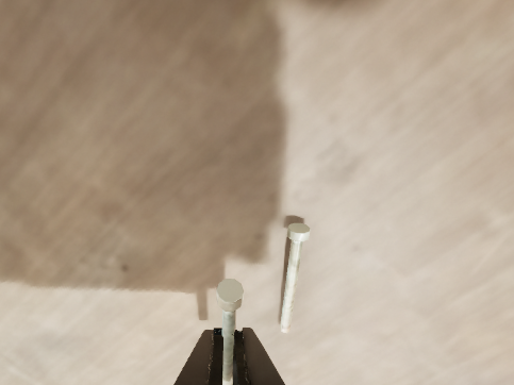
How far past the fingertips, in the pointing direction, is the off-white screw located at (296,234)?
17 mm
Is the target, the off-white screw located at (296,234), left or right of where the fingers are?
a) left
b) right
b) right
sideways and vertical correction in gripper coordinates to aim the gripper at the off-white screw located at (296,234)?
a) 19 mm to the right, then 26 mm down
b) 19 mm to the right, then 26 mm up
b) 19 mm to the right, then 26 mm up
